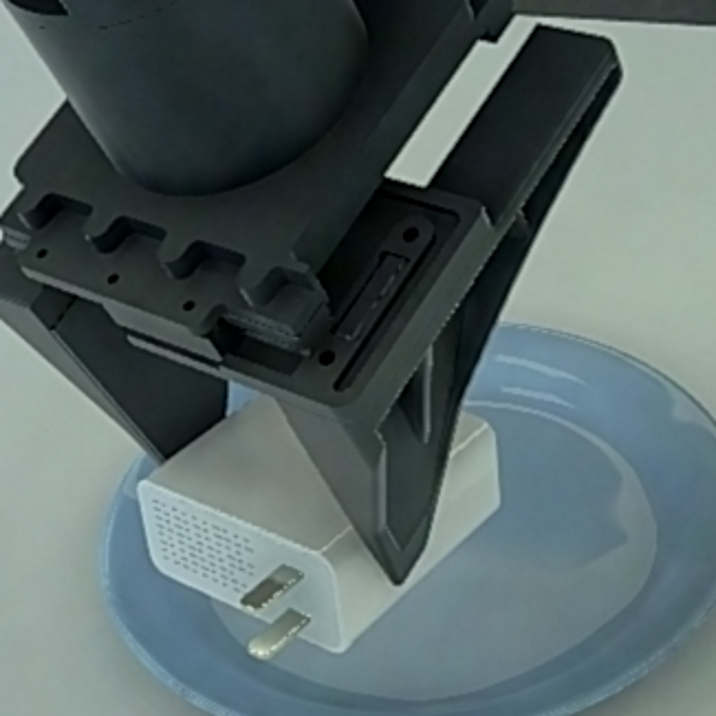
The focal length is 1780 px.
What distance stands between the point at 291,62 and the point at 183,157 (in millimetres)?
27

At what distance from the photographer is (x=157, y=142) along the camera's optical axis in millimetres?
327

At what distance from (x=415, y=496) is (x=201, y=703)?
90 millimetres

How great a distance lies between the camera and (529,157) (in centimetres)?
34.7

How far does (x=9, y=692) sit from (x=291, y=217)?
19.7 cm

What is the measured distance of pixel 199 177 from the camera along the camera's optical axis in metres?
0.334

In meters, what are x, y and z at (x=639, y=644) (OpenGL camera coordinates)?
(0.069, -0.070, -0.433)

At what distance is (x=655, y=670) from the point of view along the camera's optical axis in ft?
1.456

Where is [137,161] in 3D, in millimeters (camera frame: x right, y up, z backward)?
(-42, 37, -336)

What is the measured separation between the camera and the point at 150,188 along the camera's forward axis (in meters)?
0.343

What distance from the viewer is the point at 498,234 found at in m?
0.341

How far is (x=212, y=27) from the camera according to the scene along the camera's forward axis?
12.12 inches

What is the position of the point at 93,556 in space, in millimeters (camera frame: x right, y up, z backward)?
(-75, -57, -507)

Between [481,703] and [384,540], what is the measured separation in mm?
75

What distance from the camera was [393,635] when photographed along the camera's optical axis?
46.2 centimetres

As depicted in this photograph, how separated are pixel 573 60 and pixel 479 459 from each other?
0.099 metres

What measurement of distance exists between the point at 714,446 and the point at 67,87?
0.234 meters

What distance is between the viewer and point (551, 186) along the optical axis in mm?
361
